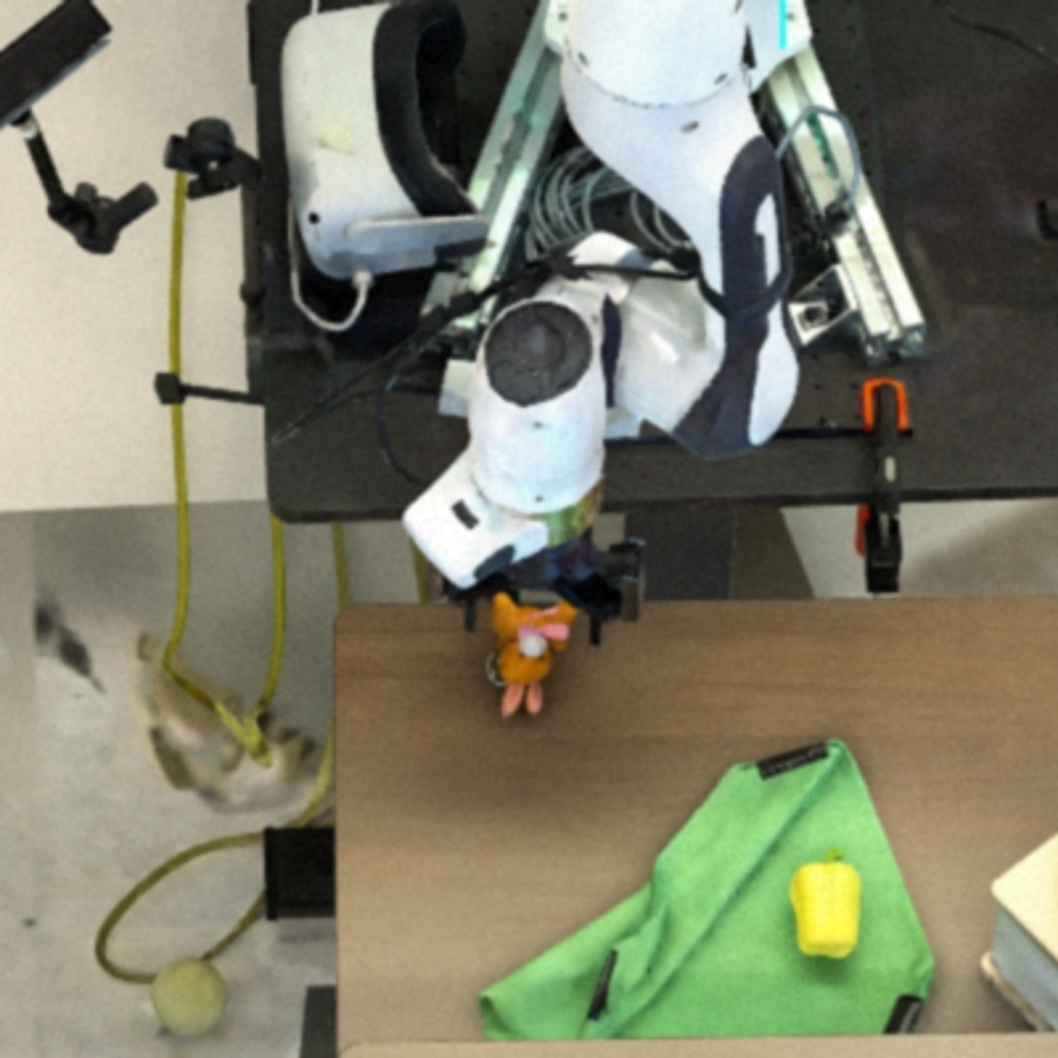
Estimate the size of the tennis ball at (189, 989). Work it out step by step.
Actual size ≈ 5.9 cm
Edges: (189, 957), (189, 1034)
Size in pixels = 1034 - 957 = 77 px
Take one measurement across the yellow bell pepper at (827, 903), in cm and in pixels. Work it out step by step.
Actual size ≈ 4.4 cm
Edges: (793, 903), (859, 903)
Size in pixels = 859 - 793 = 66 px
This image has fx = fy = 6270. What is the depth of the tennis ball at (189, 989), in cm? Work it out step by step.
Depth = focal length × actual size / size in pixels = 6270 × 5.9 / 77 = 480.4 cm
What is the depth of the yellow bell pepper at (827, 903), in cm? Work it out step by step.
Depth = focal length × actual size / size in pixels = 6270 × 4.4 / 66 = 418.0 cm
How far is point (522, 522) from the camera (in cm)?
403.5
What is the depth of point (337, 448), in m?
4.299
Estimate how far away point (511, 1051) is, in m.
3.962
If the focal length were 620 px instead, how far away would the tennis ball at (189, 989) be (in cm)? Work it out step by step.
Depth = focal length × actual size / size in pixels = 620 × 5.9 / 77 = 47.5 cm
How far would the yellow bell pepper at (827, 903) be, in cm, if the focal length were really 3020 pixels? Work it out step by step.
Depth = focal length × actual size / size in pixels = 3020 × 4.4 / 66 = 201.3 cm
